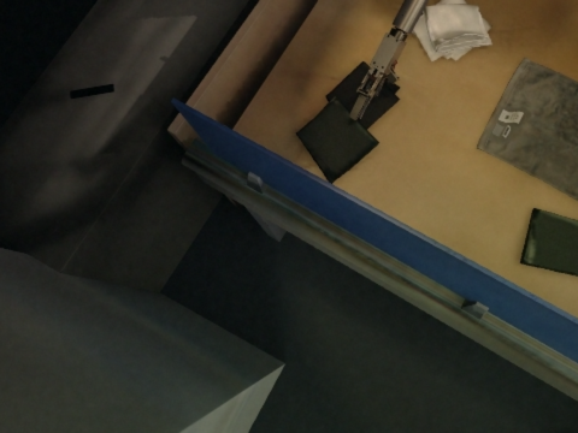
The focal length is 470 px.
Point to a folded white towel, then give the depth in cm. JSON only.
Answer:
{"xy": [466, 29], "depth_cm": 125.7}

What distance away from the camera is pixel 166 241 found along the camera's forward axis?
5.859 ft

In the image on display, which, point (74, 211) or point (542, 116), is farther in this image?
point (74, 211)

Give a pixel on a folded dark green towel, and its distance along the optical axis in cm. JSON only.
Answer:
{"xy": [335, 158], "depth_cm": 124.1}

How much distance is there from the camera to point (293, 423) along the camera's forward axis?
5.964ft

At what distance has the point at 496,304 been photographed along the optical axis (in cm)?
95.3

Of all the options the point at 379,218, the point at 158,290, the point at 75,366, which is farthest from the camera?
the point at 158,290

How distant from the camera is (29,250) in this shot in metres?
1.31

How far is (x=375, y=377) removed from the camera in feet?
5.98

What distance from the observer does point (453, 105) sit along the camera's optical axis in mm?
1260

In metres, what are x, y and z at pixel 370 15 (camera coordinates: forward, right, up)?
(1.347, 0.233, 0.578)

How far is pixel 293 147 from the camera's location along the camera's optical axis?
1.28 meters

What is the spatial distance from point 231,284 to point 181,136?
859 mm

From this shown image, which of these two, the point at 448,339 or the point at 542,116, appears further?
the point at 448,339

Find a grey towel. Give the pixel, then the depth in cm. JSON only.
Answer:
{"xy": [540, 123], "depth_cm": 121.9}

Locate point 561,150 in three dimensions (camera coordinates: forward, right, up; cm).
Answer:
(119.7, 70.5, 16.9)

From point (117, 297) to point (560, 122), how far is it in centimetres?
130.5

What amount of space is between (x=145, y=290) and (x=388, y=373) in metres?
0.99

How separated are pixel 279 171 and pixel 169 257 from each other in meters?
1.07

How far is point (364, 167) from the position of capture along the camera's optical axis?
124.8 cm
